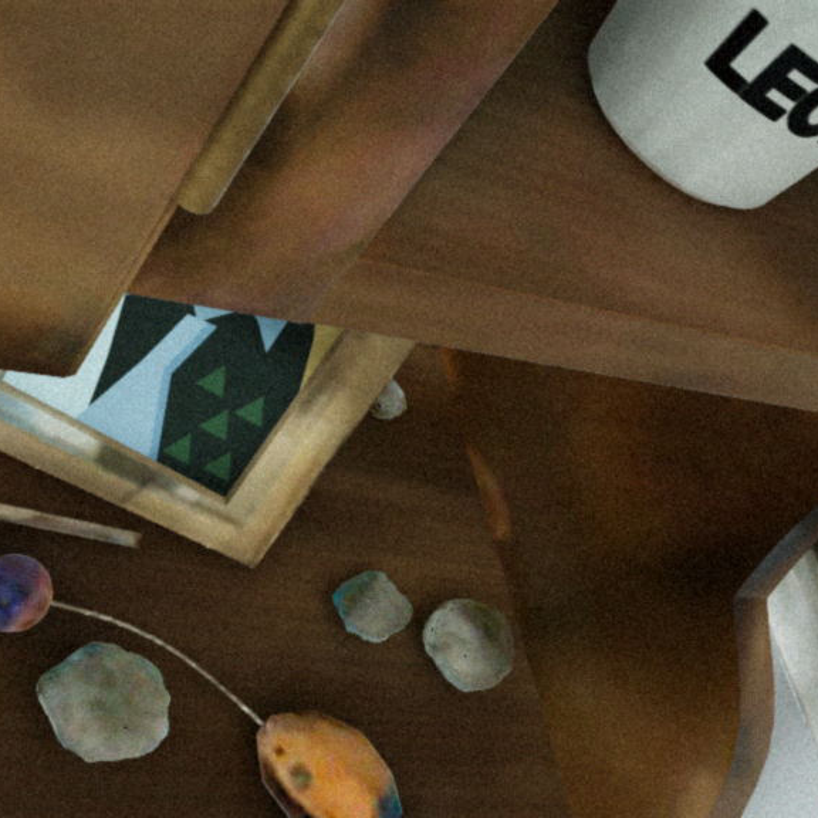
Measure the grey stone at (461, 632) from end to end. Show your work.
Physical span ~ 4.8 cm
Edges: (436, 607), (504, 675)
Apparent span = sqrt((504 - 436)**2 + (675 - 607)**2) = 96 px
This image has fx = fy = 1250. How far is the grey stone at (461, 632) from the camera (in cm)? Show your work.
Distance from the camera = focal length * physical span / apparent span = 1250 * 4.8 / 96 = 62.5 cm
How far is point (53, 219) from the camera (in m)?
0.150
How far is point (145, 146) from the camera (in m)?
0.143
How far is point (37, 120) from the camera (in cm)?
13.6
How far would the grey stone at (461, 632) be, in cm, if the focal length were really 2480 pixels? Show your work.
Distance from the camera = focal length * physical span / apparent span = 2480 * 4.8 / 96 = 124.0 cm
